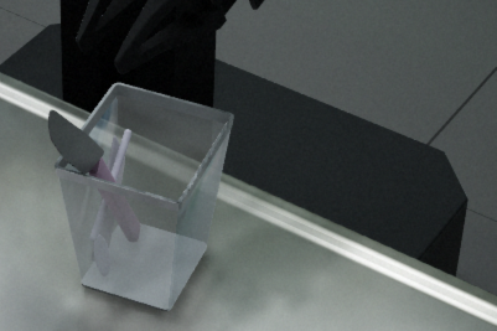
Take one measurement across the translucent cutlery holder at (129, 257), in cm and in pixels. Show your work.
Actual size ~ 13.7 cm
Opposite edges: (107, 293), (161, 93)
Size in pixels = sqrt((161 - 107)**2 + (293 - 93)**2) = 207 px
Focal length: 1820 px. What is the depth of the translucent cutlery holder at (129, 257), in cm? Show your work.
Distance from the camera = focal length * actual size / size in pixels = 1820 * 13.7 / 207 = 120.5 cm
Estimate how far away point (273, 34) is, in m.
2.789
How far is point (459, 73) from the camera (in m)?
2.722
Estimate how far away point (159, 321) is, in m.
1.193
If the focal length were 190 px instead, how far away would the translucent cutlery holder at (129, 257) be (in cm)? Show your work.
Distance from the camera = focal length * actual size / size in pixels = 190 * 13.7 / 207 = 12.6 cm
